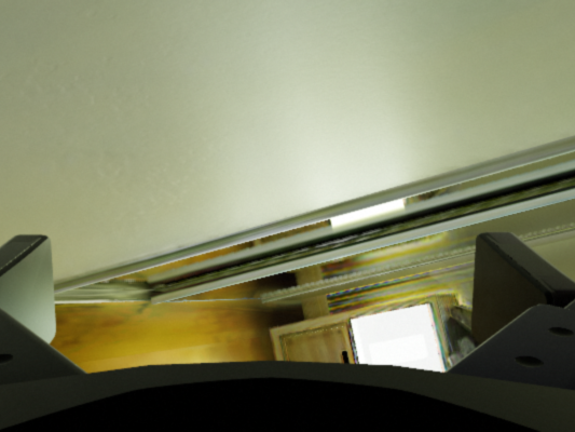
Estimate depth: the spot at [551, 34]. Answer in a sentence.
Measured from the camera, the spot at [551, 34] is 63.5 cm away.
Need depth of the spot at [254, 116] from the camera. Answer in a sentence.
The spot at [254, 116] has a depth from the camera of 68.6 cm.
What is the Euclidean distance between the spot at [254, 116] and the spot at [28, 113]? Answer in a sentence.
A straight line from the spot at [254, 116] to the spot at [28, 113] would be 21.6 cm long.
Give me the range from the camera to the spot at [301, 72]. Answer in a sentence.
The depth of the spot at [301, 72] is 60.4 cm.
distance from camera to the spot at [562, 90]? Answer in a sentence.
In this image, the depth of the spot at [562, 90] is roughly 81.0 cm.
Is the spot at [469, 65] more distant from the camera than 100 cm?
no
